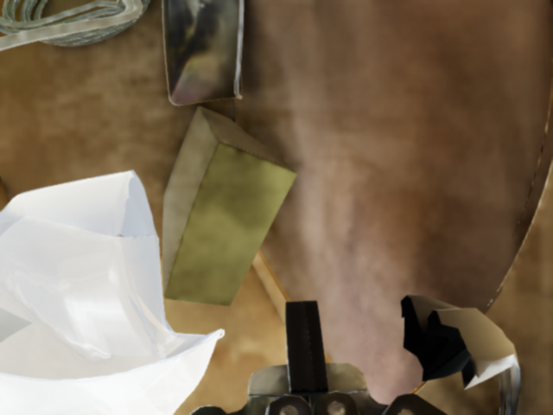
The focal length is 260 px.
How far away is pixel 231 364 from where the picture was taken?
0.480ft

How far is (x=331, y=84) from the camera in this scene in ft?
0.284

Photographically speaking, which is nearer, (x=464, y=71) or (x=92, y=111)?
(x=464, y=71)

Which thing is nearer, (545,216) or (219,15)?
(545,216)

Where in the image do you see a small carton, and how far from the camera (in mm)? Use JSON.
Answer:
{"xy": [224, 169], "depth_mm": 102}

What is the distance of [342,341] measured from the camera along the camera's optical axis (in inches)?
4.37

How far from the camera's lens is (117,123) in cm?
17.3

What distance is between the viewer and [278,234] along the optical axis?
0.540ft

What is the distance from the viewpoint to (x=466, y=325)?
13 millimetres

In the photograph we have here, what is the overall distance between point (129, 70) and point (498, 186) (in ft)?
0.733

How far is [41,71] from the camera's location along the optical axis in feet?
0.401

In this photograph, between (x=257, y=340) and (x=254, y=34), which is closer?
(x=254, y=34)

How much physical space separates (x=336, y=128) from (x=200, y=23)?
103mm

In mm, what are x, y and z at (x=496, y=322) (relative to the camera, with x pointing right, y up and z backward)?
(54, -28, -42)

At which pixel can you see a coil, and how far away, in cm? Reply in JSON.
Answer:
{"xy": [86, 27], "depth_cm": 4.8}

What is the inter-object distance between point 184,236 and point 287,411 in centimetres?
8.2

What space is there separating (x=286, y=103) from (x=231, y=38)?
5.7cm

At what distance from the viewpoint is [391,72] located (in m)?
0.061

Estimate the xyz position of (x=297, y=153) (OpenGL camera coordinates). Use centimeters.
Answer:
(1.0, 2.6, -12.1)
